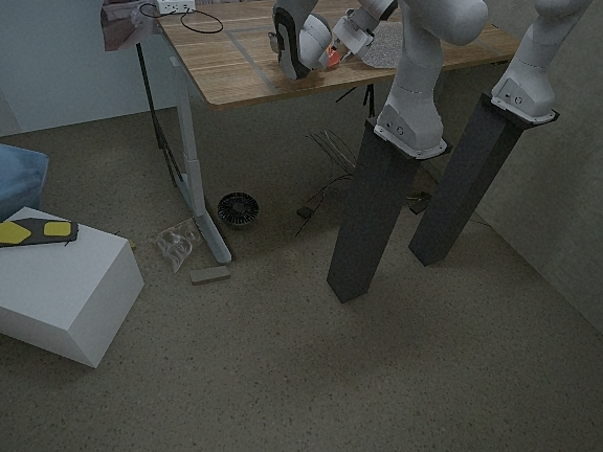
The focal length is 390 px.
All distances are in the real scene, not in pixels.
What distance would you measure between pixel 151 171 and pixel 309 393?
4.892ft

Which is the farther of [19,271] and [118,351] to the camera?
[118,351]

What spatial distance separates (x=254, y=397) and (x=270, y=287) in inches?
19.24

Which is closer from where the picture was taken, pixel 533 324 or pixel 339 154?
pixel 533 324

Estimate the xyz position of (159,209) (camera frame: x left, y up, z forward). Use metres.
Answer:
(0.733, 0.083, 2.037)

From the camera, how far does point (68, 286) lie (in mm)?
1351

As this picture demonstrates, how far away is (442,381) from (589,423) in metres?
0.591

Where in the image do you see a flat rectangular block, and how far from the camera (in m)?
(203, 275), 1.754 m

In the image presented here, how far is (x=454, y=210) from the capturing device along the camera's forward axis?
65.03 inches

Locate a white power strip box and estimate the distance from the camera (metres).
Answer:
(165, 4), 1.528 metres

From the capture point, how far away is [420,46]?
3.184 ft

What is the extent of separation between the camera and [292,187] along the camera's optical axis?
7.364 feet

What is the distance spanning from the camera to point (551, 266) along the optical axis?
75.38 inches

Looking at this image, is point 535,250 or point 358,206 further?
point 535,250

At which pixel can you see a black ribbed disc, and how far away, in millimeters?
[237, 212], 1972 millimeters

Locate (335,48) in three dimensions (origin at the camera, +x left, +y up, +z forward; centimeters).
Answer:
(-12.8, 66.3, 146.2)

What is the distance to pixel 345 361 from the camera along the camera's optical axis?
158.5 centimetres

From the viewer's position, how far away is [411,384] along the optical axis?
1546 millimetres

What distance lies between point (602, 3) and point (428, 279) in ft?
4.256

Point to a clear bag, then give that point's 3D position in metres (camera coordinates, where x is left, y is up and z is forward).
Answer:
[170,250], at (0.621, -0.117, 1.858)

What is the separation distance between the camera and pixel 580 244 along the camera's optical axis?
1.757 metres
